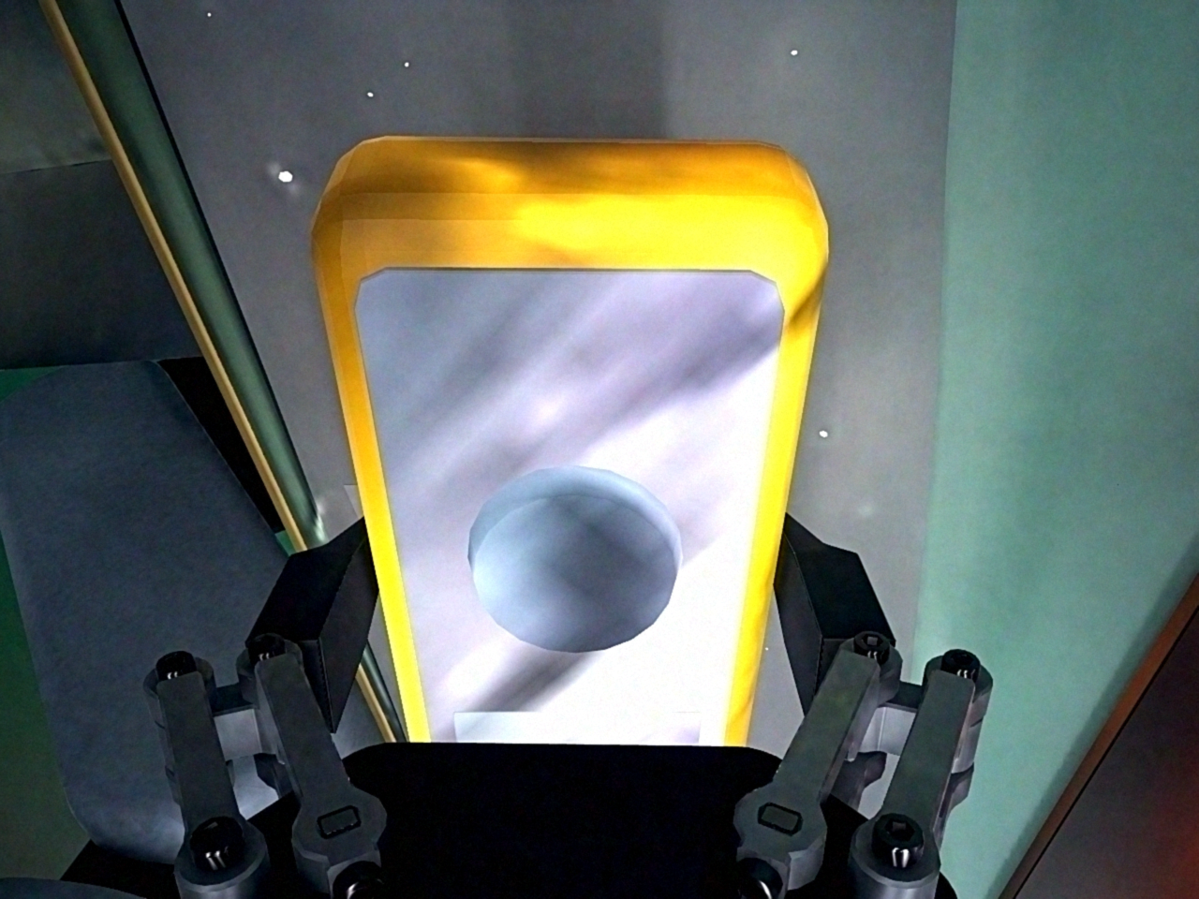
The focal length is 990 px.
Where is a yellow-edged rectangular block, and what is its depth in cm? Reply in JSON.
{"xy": [581, 502], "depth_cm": 16.9}
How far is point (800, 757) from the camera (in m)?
0.126
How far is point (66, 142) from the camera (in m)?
0.580
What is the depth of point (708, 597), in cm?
19.3
